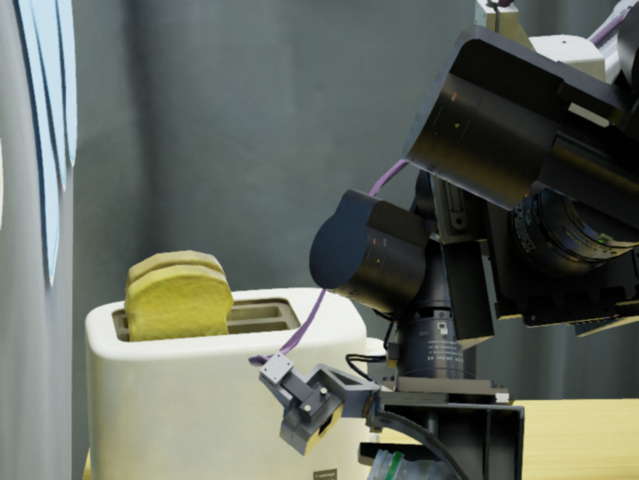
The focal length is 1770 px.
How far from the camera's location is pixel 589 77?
2.819 ft

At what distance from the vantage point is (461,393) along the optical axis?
1201mm

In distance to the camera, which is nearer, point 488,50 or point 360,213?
point 488,50

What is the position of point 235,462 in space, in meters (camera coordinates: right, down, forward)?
(-0.068, 0.181, 1.450)

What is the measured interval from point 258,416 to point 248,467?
1.80 inches

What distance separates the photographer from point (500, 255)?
92.5cm

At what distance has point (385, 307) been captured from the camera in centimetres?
122.8

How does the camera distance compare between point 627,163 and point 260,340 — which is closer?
point 627,163

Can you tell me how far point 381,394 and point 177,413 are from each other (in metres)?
0.299

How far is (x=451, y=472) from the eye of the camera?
118.9 cm

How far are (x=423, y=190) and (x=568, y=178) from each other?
451mm

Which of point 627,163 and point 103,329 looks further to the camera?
point 103,329

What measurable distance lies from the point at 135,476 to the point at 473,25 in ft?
2.288

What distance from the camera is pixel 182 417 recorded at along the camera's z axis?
1.430 meters

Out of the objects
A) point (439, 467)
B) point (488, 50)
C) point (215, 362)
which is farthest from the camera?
point (215, 362)

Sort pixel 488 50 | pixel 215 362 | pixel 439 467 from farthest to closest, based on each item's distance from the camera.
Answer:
pixel 215 362
pixel 439 467
pixel 488 50

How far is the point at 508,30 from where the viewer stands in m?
0.935

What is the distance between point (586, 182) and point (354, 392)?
423 mm

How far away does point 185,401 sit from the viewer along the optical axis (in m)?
1.427

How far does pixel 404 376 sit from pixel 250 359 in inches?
4.31

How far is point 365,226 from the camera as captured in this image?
119.6 centimetres

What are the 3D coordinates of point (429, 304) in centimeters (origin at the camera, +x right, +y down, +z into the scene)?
(7.7, 4.5, 123.7)

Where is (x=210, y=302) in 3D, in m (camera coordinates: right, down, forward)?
(-0.089, 0.051, 1.444)
